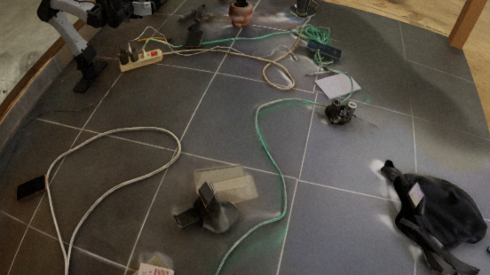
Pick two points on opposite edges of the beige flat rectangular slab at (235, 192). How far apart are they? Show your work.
True size ≈ 8.0 cm
Edges: (232, 177), (238, 203)
Size in pixels = sqrt((238 - 232)^2 + (203 - 177)^2) = 27 px
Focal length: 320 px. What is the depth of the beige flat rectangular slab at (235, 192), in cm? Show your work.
Depth = focal length * true size / size in pixels = 320 * 8.0 / 27 = 94.8 cm
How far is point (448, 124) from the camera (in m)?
1.21
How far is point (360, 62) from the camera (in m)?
1.35
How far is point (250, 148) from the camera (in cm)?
102.2
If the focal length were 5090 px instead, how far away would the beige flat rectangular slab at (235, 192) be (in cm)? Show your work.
Depth = focal length * true size / size in pixels = 5090 * 8.0 / 27 = 1508.1 cm
